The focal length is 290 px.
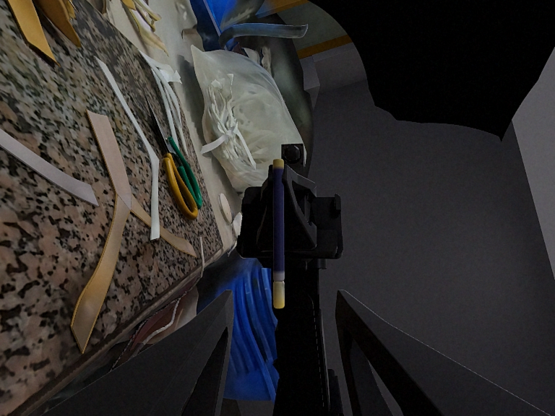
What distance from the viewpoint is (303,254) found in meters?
0.273

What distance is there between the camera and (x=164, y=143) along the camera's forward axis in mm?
419

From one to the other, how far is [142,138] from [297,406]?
14.81 inches

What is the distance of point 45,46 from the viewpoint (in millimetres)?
237

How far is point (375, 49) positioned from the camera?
0.050ft

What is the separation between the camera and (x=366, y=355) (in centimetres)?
8.4

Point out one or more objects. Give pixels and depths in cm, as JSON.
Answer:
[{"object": "white angled strip", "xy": [155, 174], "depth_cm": 37.4}, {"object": "navy pen", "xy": [279, 289], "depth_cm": 20.3}, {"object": "scissors", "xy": [169, 145], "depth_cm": 43.0}]

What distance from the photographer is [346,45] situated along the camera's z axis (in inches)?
65.43

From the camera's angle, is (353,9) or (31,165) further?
(31,165)

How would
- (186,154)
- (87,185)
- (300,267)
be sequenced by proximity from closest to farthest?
1. (87,185)
2. (300,267)
3. (186,154)

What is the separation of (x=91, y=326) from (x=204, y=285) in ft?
2.314

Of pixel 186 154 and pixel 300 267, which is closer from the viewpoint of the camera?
pixel 300 267

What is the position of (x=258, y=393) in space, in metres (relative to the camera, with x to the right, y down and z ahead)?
(-0.052, 0.505, 0.788)

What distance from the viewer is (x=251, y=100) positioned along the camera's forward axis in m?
0.854

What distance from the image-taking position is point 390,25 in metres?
0.015

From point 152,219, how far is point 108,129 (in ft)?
0.341

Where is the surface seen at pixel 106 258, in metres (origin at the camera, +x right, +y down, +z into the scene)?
(-0.141, 0.041, 0.238)

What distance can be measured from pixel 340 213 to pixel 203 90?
0.543 meters
